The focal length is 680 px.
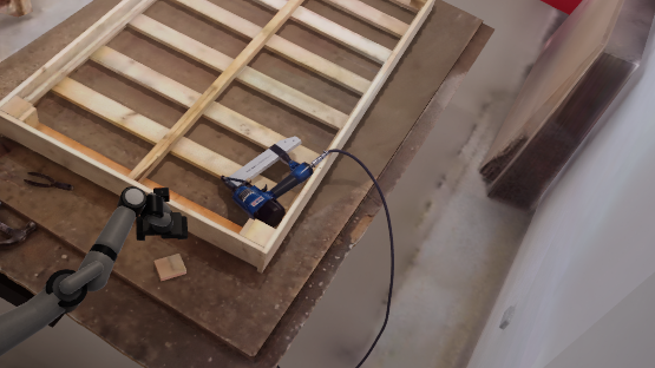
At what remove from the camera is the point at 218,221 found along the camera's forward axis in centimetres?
229.0

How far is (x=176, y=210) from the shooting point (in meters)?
2.203

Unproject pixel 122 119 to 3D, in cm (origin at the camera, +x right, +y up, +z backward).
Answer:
(-73.7, 23.1, -246.8)

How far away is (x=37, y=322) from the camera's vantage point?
57.89 inches

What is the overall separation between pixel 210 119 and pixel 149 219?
2.913 ft

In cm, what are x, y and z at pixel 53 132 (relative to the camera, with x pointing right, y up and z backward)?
(-94.3, 17.7, -237.3)

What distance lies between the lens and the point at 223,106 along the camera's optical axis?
8.557 feet

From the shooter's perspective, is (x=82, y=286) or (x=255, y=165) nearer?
(x=82, y=286)

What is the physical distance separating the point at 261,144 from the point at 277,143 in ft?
0.300

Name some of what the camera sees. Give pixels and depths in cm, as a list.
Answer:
- pale wooden block (165,270): 216.7 cm
- pliers (41,175): 229.2 cm
- blue nail gun (269,209): 224.2 cm

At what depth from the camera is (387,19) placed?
314.5 centimetres

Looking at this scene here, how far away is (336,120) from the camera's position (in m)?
2.686

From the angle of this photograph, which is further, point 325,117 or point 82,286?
point 325,117

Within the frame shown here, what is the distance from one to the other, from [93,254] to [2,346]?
0.279 metres

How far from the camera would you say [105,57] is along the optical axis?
2.637 m

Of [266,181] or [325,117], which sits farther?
[325,117]

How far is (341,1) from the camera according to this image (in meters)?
3.152

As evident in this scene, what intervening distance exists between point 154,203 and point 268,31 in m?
1.319
